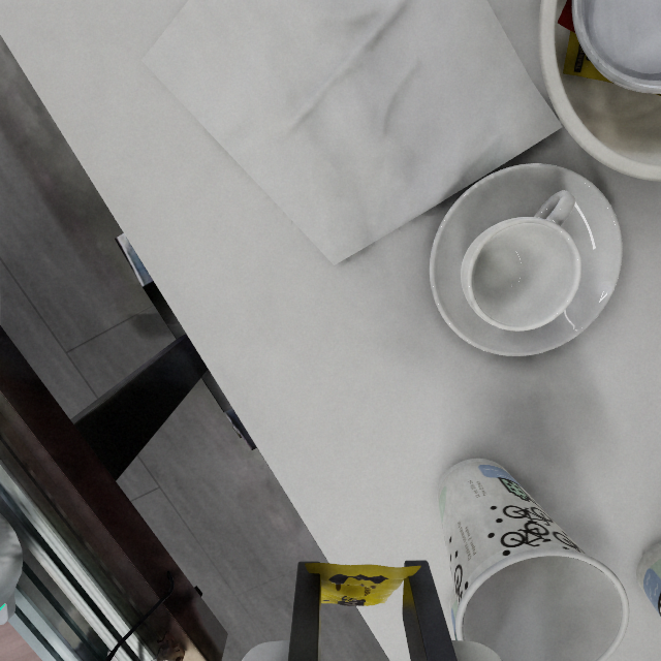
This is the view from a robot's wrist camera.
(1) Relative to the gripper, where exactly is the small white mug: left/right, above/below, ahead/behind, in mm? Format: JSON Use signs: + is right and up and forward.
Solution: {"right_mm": 122, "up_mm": 92, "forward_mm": 155}
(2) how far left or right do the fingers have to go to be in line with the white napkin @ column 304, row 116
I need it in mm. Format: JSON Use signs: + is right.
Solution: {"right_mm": -26}
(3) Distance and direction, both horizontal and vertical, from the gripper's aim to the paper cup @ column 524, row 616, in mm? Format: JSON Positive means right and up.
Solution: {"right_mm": 111, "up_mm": -122}
